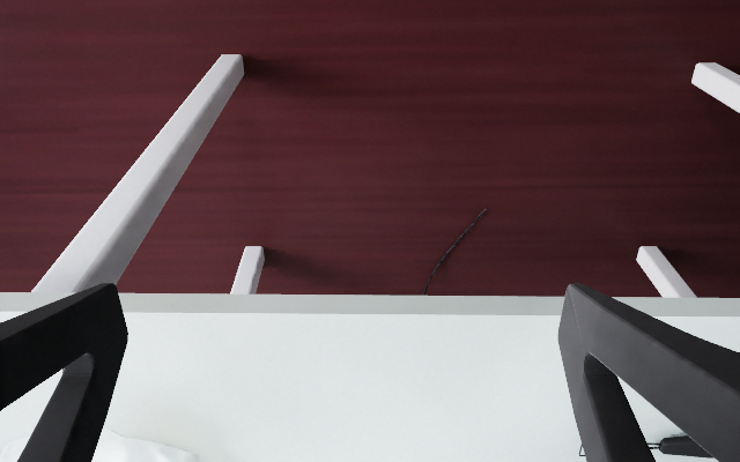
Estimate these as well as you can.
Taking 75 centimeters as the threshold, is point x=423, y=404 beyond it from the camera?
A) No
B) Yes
A
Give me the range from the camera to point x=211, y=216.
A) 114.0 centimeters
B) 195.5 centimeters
A
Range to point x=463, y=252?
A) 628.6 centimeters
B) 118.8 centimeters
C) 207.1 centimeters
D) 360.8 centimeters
B
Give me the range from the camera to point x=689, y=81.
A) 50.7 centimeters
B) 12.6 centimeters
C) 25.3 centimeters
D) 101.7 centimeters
D
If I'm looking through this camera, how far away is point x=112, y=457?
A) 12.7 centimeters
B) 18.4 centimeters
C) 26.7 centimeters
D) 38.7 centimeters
D
